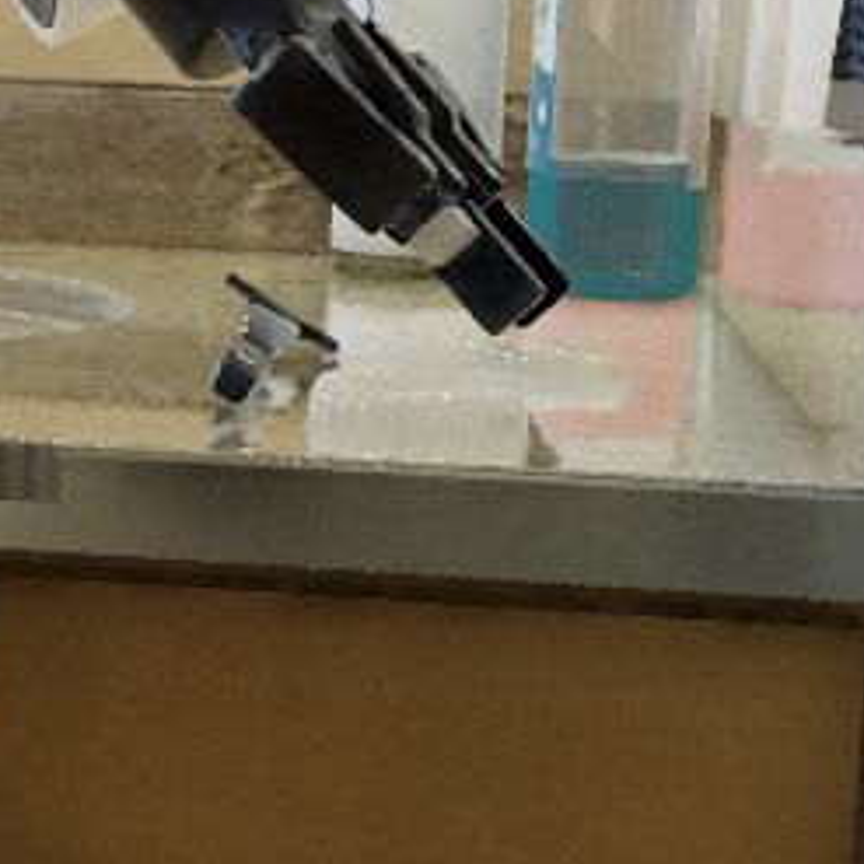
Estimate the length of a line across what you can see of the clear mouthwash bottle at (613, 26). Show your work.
Physical size ≈ 7.5 cm
Edge pixels: (535, 22), (716, 32)
Apparent size = √((716 − 535)² + (32 − 22)²) = 181 px
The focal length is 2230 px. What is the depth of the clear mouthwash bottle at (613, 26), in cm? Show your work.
Depth = focal length × physical size ÷ apparent size = 2230 × 7.5 ÷ 181 = 92.4 cm
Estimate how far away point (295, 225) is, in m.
1.092
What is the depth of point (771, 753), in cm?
56.6
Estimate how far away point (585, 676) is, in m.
0.569
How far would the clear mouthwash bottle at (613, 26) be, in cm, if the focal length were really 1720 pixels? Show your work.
Depth = focal length × physical size ÷ apparent size = 1720 × 7.5 ÷ 181 = 71.3 cm
